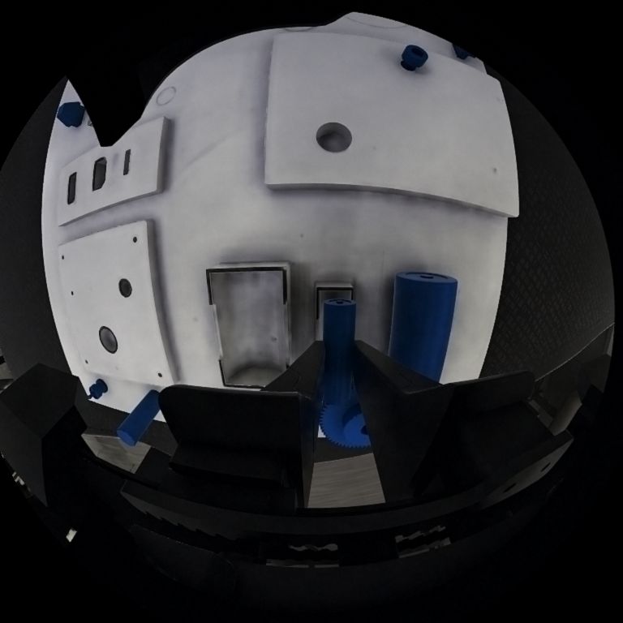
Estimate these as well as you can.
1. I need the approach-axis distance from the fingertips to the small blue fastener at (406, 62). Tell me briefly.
0.8 cm.
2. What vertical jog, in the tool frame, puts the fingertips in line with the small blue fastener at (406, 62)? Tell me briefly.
Roughly 15.6 cm up.
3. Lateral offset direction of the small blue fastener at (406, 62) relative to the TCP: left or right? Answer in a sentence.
I'm going with right.
